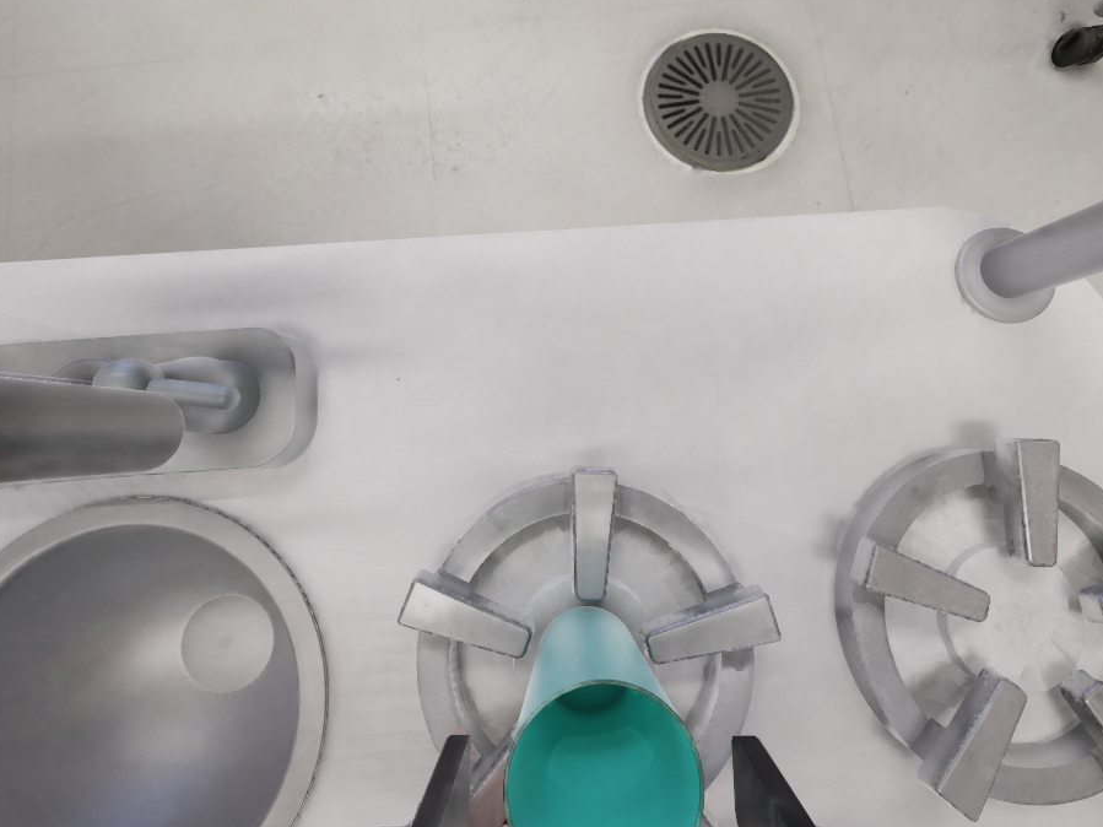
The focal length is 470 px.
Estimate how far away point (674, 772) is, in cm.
13.0
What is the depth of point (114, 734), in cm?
22.7
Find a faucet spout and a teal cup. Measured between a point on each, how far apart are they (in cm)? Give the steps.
Faucet spout: at (25, 438), depth ≈ 8.3 cm
Teal cup: at (600, 776), depth ≈ 14.7 cm
Offset across the image ≈ 15.6 cm
Depth offset = 14.7 - 8.3 = 6.4 cm
Total distance = sqrt(offset across the image^2 + depth offset^2) = sqrt(15.6^2 + 6.4^2) = 16.9 cm
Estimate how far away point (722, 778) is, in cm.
18.8
